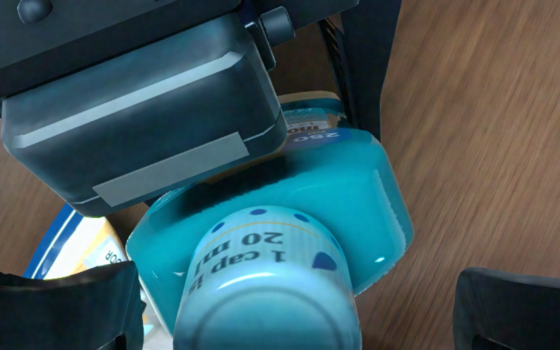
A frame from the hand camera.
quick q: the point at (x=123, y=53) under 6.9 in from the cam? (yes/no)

Yes.

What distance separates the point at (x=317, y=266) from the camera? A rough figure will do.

Its depth is about 4 in.

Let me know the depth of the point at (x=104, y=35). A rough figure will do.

The camera is 3 in from the point at (x=104, y=35).

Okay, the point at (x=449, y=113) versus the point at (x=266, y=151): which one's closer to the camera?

The point at (x=266, y=151) is in front.

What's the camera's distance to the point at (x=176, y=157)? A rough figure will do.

4 in, roughly.

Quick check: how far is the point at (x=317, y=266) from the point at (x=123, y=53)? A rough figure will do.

Close to 2 in.

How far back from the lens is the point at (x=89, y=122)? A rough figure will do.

3 in or so.

